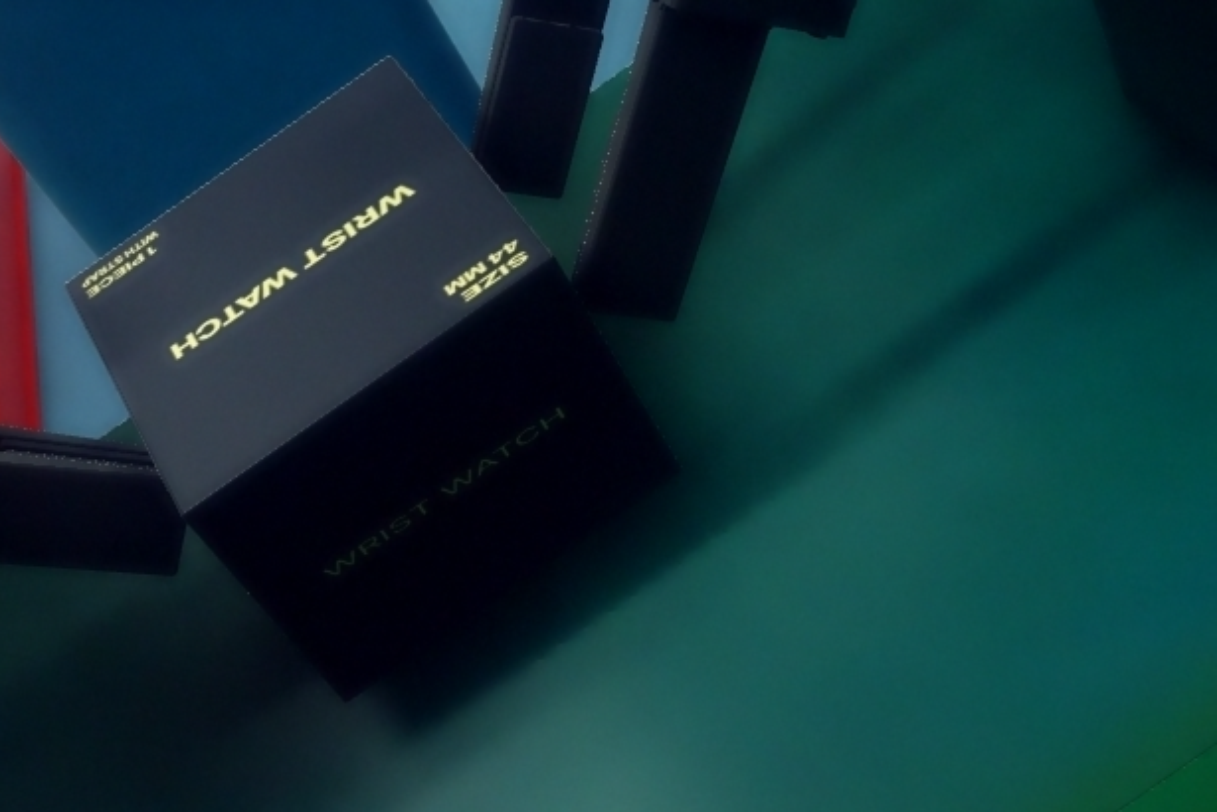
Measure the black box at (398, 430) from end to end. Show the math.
Physical span: about 11.5 cm
Edge pixels: (219, 174), (510, 590)
Span in pixels = sqrt((510 - 219)^2 + (590 - 174)^2) = 508 px
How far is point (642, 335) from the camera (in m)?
0.585
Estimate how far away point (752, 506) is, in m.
0.537
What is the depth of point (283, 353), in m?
0.493
